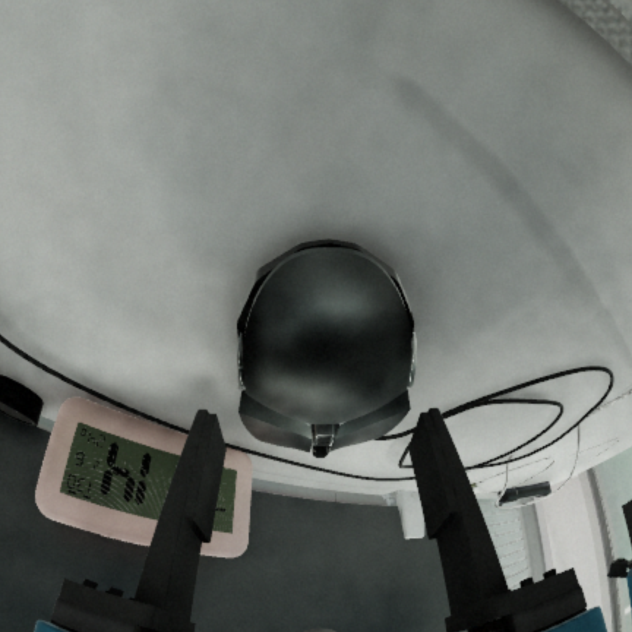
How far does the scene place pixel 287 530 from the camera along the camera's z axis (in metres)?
0.248

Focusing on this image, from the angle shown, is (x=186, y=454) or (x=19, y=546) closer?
(x=186, y=454)

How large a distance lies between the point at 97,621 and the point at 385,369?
0.104 m

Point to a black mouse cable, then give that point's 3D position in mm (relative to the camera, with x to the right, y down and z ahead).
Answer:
[482, 400], at (95, 47, 174)

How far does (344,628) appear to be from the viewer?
209 millimetres

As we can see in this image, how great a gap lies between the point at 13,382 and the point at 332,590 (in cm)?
30.0

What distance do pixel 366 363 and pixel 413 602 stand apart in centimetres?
34.1

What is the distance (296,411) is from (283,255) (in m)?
0.050

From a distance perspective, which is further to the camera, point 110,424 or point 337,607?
point 337,607

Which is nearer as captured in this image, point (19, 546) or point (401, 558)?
point (19, 546)

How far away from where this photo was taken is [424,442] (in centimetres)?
10.8

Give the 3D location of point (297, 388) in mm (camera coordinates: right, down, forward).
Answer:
(-5, 22, 100)

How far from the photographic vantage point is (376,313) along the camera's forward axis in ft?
0.303

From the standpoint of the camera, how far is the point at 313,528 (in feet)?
0.860

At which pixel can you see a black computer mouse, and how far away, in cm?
[347,360], 9.5 cm

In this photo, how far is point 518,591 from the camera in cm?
5.2

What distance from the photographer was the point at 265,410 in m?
0.115

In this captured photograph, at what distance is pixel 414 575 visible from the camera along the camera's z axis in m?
0.282

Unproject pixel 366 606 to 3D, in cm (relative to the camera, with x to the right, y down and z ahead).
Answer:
(5.0, 27.0, 23.3)
